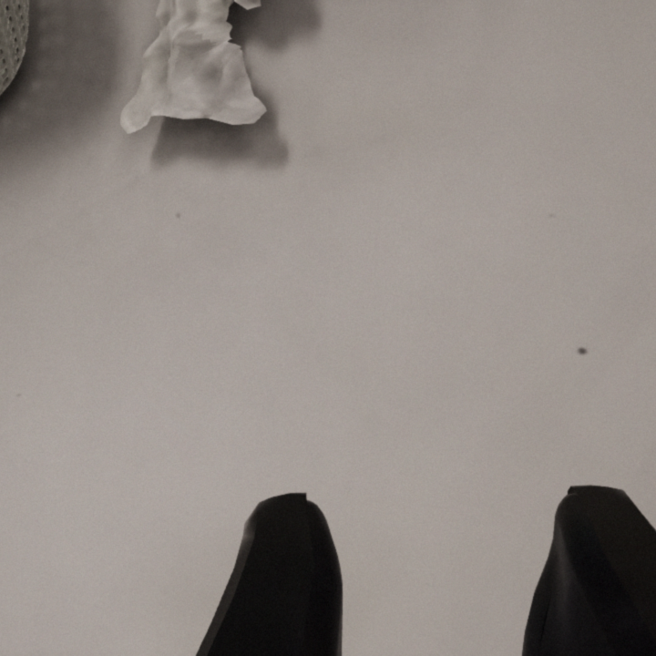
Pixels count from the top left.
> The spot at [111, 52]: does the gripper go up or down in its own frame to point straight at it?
In gripper coordinates, the vertical direction toward the spot at [111, 52] is down.
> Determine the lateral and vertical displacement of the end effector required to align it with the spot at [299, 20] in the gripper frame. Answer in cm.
To center the spot at [299, 20] on the tool axis, the gripper moves 1.8 centimetres to the left and 2.5 centimetres down.
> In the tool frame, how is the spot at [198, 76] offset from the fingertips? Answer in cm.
The TCP reaches the spot at [198, 76] after a tool-frame translation of 5.0 centimetres to the left, 3.2 centimetres down and 27.3 centimetres forward.
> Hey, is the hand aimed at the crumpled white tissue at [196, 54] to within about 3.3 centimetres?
Nope.
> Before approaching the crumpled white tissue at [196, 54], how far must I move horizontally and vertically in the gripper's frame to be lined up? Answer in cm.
The alignment correction needed for the crumpled white tissue at [196, 54] in gripper coordinates is 5.2 centimetres to the left and 2.8 centimetres down.
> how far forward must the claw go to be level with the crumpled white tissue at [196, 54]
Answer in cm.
The crumpled white tissue at [196, 54] lies ahead of the gripper tips, along the gripper axis, by 28.6 centimetres.
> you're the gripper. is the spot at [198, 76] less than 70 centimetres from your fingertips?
Yep.
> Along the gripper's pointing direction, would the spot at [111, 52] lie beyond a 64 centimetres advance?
Nope.
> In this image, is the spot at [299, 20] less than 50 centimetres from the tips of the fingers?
Yep.
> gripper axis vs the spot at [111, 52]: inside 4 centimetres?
Nope.
